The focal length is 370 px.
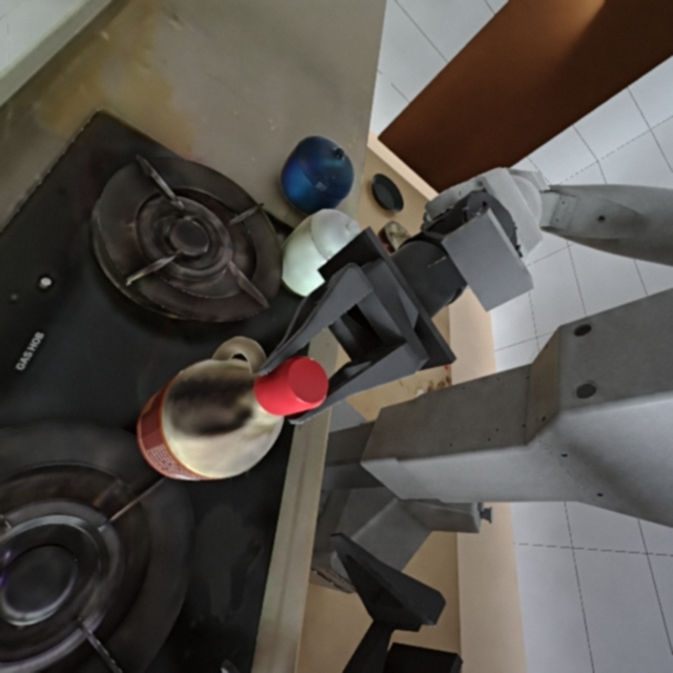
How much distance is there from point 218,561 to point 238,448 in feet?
0.896

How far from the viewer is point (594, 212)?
61.8 centimetres

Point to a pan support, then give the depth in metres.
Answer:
[209, 183], 0.557 metres

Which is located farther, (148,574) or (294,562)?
(294,562)

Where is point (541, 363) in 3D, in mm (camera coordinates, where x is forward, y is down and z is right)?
(616, 45, 340)

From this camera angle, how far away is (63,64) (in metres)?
0.514

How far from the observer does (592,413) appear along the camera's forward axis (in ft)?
1.506

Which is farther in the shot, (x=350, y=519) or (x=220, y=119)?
(x=350, y=519)

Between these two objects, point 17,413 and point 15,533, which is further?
point 17,413

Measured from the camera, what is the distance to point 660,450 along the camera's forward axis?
456 mm

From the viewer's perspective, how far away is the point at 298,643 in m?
0.462

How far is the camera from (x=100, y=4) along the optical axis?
0.543 meters

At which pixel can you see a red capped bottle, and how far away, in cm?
(196, 436), 24.0 cm

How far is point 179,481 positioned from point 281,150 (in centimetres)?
64.7

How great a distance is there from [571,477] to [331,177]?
0.624 meters

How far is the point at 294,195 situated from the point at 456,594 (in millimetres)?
1820

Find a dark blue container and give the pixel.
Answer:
(293,192)

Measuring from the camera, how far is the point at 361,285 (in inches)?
8.38

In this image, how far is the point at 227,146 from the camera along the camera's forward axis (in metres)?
0.668

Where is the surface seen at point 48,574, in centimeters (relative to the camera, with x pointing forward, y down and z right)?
(31.8, 20.5, -24.7)
